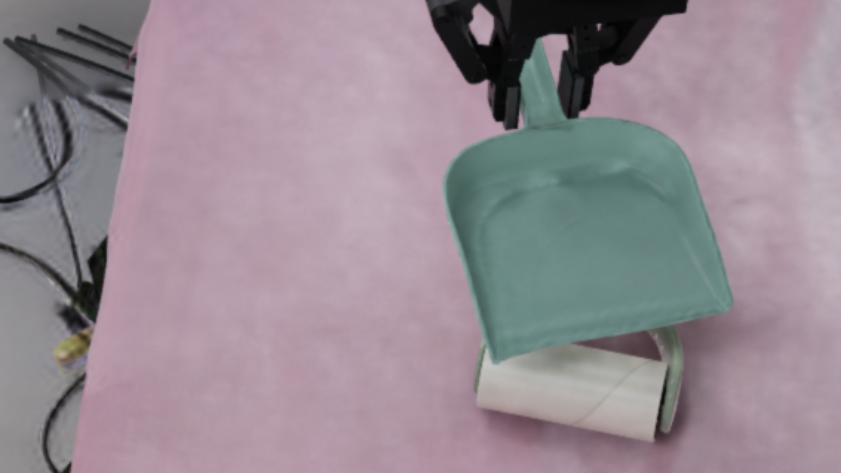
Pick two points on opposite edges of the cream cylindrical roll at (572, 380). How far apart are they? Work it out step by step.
Actual span ~ 4.4 cm
Edges: (564, 423), (579, 345)
Span in pixels = sqrt((579 - 564)**2 + (423 - 345)**2) = 79 px
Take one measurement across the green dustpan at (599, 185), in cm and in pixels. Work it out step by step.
Actual span ~ 13.6 cm
Edges: (450, 231), (688, 158)
Span in pixels = sqrt((688 - 450)**2 + (231 - 158)**2) = 249 px
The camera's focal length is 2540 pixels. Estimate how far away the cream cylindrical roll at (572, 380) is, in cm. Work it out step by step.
Depth = focal length * actual span / span in pixels = 2540 * 4.4 / 79 = 141.5 cm
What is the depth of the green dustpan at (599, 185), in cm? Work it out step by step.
Depth = focal length * actual span / span in pixels = 2540 * 13.6 / 249 = 138.7 cm
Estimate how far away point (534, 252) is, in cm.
136.7
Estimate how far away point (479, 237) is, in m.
1.371
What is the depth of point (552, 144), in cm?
139.3
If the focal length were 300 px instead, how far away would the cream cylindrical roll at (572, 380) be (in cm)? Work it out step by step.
Depth = focal length * actual span / span in pixels = 300 * 4.4 / 79 = 16.7 cm
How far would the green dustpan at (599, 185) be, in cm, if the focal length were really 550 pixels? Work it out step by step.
Depth = focal length * actual span / span in pixels = 550 * 13.6 / 249 = 30.0 cm
